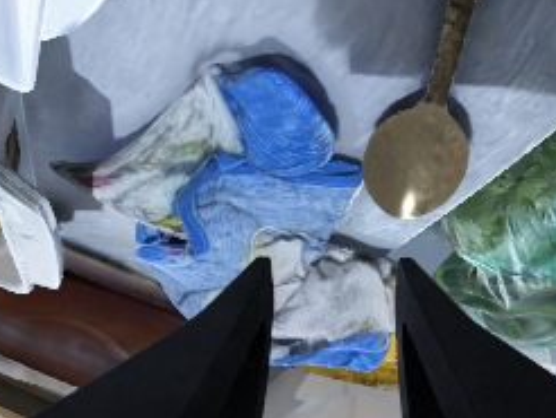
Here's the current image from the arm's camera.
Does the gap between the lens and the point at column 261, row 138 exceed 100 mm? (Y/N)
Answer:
Y
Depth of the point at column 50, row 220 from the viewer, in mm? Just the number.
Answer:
185
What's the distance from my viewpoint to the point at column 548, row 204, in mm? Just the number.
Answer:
256
